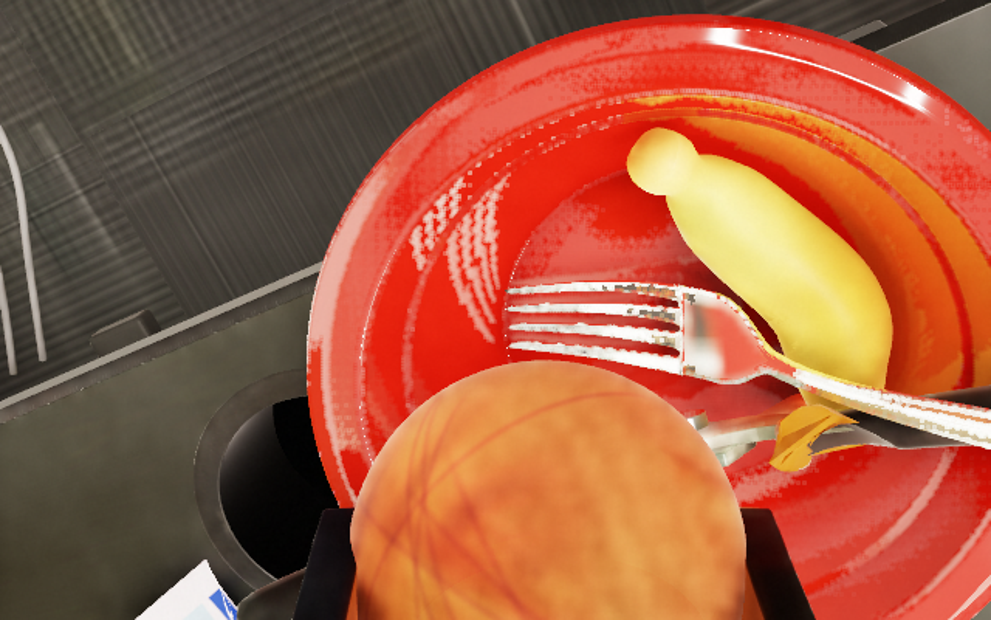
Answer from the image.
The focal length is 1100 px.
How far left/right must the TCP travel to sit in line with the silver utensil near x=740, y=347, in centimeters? It comes to 5.2 centimeters to the right.
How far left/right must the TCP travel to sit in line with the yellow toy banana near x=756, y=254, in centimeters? It comes to 5.3 centimeters to the right.
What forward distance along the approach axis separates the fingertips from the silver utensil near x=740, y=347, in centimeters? 9.4 centimeters more.
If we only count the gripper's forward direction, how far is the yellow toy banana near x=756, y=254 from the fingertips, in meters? Around 0.090 meters to go.
